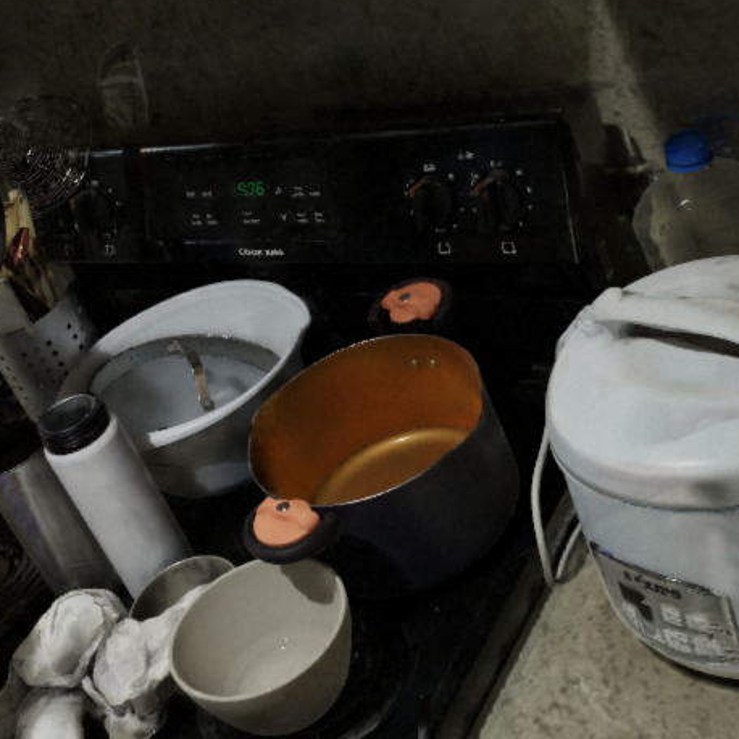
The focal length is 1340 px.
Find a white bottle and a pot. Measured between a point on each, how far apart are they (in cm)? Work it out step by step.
White bottle: pixel (89, 475), depth ~ 124.1 cm
Pot: pixel (426, 488), depth ~ 112.6 cm
Gap across the image ~ 29.9 cm
Depth gap = 124.1 - 112.6 = 11.5 cm
Straight-line distance = sqrt(gap across the image**2 + depth gap**2) = sqrt(29.9**2 + 11.5**2) = 32.0 cm
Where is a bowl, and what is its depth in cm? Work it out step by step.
Position in the image: (270, 649)
Opposite edges: (168, 646), (351, 646)
Apparent span = 351 - 168 = 183 px
Actual span ~ 15.7 cm
Depth = focal length * actual span / apparent span = 1340 * 15.7 / 183 = 115.0 cm
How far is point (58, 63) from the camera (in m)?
1.684
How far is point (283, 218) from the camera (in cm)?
145.0
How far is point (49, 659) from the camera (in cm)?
118.4
